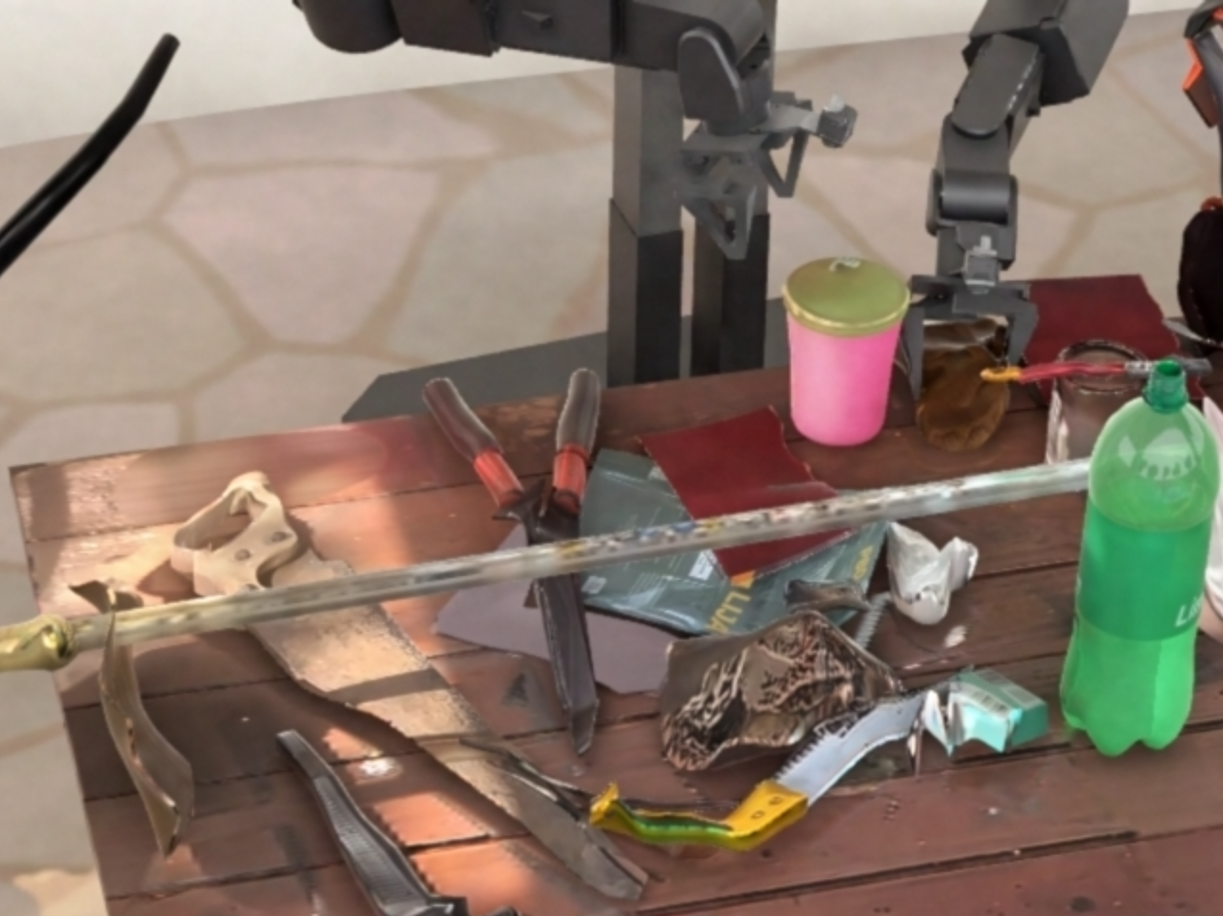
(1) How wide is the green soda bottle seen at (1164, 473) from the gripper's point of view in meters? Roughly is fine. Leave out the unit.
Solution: 0.1
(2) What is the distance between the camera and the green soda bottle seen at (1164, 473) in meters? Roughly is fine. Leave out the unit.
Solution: 2.9
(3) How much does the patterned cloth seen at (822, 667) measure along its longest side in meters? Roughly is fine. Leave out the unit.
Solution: 0.2
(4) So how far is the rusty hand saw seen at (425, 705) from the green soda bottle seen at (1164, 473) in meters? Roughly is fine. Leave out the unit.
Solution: 0.6
